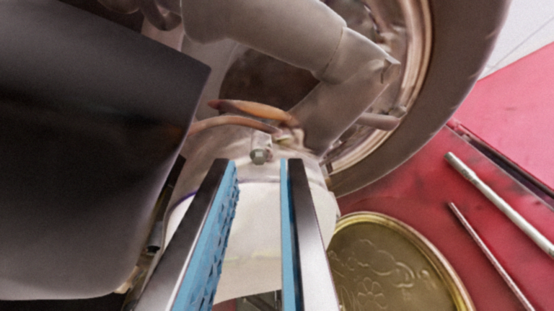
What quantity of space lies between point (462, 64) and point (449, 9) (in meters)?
0.054

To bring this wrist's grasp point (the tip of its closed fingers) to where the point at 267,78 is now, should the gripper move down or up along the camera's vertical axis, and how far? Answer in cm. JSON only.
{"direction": "up", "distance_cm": 8.0}

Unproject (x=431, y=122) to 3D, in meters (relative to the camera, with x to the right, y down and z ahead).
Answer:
(0.181, -0.039, 0.221)

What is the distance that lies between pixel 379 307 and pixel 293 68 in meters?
0.361

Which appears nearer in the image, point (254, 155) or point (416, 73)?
point (254, 155)

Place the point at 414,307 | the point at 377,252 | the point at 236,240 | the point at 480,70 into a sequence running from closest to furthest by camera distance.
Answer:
the point at 236,240
the point at 480,70
the point at 414,307
the point at 377,252

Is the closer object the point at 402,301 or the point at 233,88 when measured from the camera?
the point at 233,88

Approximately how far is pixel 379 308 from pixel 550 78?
54.1cm

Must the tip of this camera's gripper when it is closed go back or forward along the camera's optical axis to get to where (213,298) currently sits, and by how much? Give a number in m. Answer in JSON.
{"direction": "back", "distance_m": 0.033}

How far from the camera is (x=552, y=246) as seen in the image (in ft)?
0.584

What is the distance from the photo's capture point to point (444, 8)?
14.9cm

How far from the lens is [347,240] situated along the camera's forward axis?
37.2 centimetres

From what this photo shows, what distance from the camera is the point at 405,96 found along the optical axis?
216mm

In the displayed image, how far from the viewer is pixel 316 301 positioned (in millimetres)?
35

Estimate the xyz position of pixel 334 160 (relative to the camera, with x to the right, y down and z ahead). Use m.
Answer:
(0.090, 0.009, 0.296)

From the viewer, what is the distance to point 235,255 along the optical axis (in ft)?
0.348

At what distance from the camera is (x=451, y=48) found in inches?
6.63

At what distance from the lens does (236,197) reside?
7.7 centimetres

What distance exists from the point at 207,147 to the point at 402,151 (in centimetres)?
24.7

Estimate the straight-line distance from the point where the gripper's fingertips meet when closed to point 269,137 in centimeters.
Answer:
5.4

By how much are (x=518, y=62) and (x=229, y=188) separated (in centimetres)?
68.3

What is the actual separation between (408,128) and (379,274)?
0.772 feet

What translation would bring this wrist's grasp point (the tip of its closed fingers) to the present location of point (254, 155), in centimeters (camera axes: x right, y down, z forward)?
(-0.6, -0.9, 3.5)

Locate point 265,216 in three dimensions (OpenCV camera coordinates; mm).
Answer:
(-7, 36, 112)

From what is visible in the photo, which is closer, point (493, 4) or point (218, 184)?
point (218, 184)

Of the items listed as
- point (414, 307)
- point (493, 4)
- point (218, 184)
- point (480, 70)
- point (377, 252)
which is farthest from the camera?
point (377, 252)

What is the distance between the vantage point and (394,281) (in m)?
0.281
